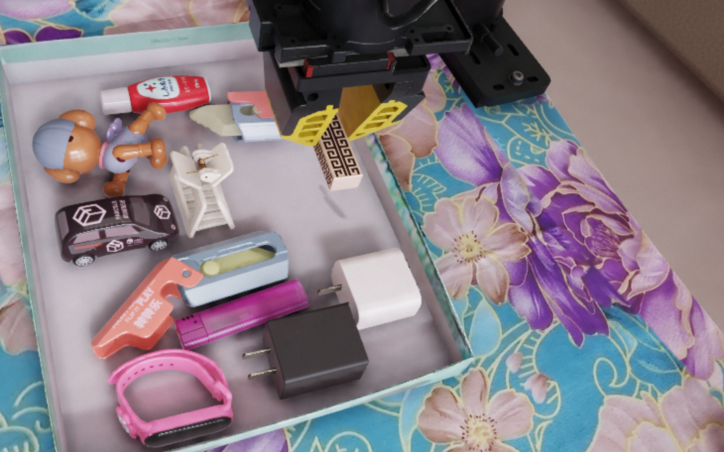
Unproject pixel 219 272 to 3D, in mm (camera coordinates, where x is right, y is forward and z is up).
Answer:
(-87, 423, -28)

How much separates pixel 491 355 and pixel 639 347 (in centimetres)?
11.0

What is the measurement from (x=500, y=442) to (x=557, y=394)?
2.10 inches

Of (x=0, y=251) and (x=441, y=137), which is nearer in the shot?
(x=0, y=251)

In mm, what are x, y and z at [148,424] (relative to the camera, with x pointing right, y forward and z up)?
(-112, 360, -104)

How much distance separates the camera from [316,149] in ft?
1.340

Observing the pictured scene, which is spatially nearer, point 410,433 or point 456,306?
point 410,433

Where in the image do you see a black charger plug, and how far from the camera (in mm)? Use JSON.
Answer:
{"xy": [334, 353], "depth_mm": 394}

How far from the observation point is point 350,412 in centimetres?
41.0

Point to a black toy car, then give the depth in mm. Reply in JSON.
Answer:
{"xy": [88, 229], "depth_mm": 405}

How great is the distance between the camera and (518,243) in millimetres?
505

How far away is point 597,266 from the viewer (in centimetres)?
50.8

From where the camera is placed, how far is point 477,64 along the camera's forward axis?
57.3cm

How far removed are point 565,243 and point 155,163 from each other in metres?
0.298

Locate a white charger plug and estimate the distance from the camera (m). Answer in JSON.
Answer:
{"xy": [377, 277], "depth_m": 0.429}

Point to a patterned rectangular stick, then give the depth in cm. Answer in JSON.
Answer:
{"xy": [326, 149], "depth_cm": 40.0}

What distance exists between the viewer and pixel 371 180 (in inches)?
19.86

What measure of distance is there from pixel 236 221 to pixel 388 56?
7.08 inches

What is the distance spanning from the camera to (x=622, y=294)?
498 millimetres

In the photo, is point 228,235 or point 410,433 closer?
point 410,433

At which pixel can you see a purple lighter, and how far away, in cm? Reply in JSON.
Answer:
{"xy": [216, 322], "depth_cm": 40.8}

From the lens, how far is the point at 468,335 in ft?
1.488
